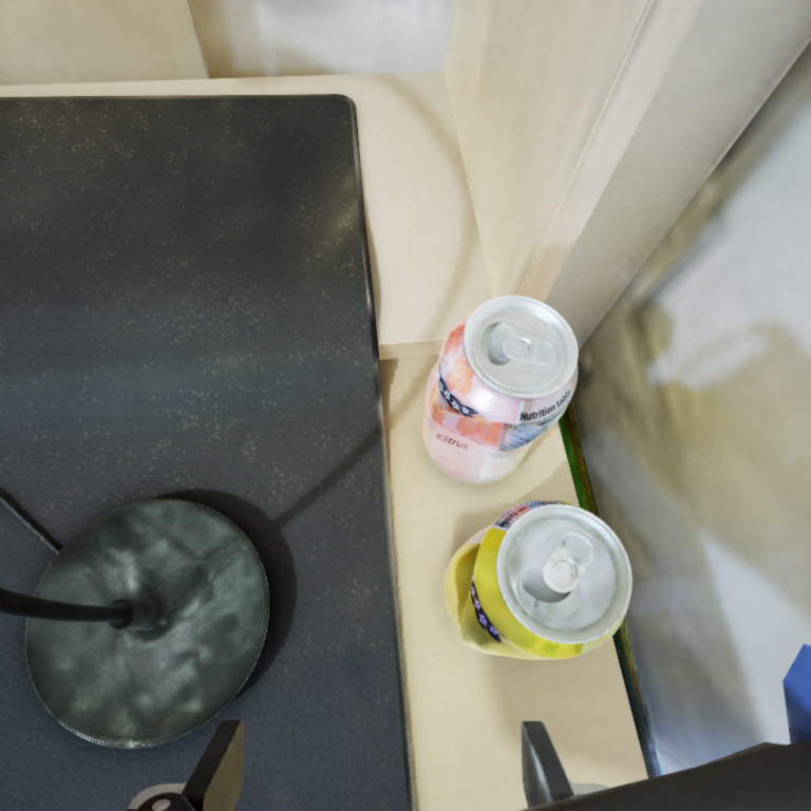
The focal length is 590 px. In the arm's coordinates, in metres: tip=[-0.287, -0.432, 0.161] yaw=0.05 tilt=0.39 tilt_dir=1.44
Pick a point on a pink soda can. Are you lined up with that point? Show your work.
Pink soda can: at (524, 381)
Going straight down, the gripper lands at: (374, 695)
Gap right in the image ≈ 0.063 m
Gap up in the image ≈ 0.136 m
Image right, in the arm's axes = (cos(yaw), sin(yaw)) = (cos(0.05), sin(0.05)) = (0.999, 0.050)
Image up, in the arm's axes = (-sin(yaw), cos(yaw)) = (-0.050, 0.999)
Move = gap right * image right + gap up * image up = 0.063 * (0.999, 0.050) + 0.136 * (-0.050, 0.999) = (0.056, 0.139) m
New position = tip + move = (-0.287, -0.432) + (0.056, 0.139) = (-0.231, -0.293) m
Distance to move = sqrt(0.056^2 + 0.139^2) = 0.150 m
Lined up (within 0.02 m)? 0.150 >= 0.02, so no
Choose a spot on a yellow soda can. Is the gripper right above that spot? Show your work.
Yellow soda can: at (570, 604)
Going straight down, the gripper lands at: (374, 695)
Gap right in the image ≈ 0.098 m
Gap up in the image ≈ 0.044 m
Image right, in the arm's axes = (cos(yaw), sin(yaw)) = (cos(0.05), sin(0.05)) = (0.999, 0.050)
Image up, in the arm's axes = (-sin(yaw), cos(yaw)) = (-0.050, 0.999)
Move = gap right * image right + gap up * image up = 0.098 * (0.999, 0.050) + 0.044 * (-0.050, 0.999) = (0.096, 0.049) m
New position = tip + move = (-0.287, -0.432) + (0.096, 0.049) = (-0.191, -0.383) m
Distance to move = sqrt(0.096^2 + 0.049^2) = 0.108 m
Lined up (within 0.02 m)? 0.108 >= 0.02, so no
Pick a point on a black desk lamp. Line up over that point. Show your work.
Black desk lamp: at (156, 622)
Going straight down, the gripper lands at: (374, 695)
Gap right in the image ≈ -0.111 m
Gap up in the image ≈ 0.036 m
Image right, in the arm's axes = (cos(yaw), sin(yaw)) = (cos(0.05), sin(0.05)) = (0.999, 0.050)
Image up, in the arm's axes = (-sin(yaw), cos(yaw)) = (-0.050, 0.999)
Move = gap right * image right + gap up * image up = -0.111 * (0.999, 0.050) + 0.036 * (-0.050, 0.999) = (-0.113, 0.030) m
New position = tip + move = (-0.287, -0.432) + (-0.113, 0.030) = (-0.400, -0.402) m
Distance to move = sqrt((-0.113)^2 + 0.030^2) = 0.117 m
Lined up before the move (within 0.02 m)? 0.117 >= 0.02, so no
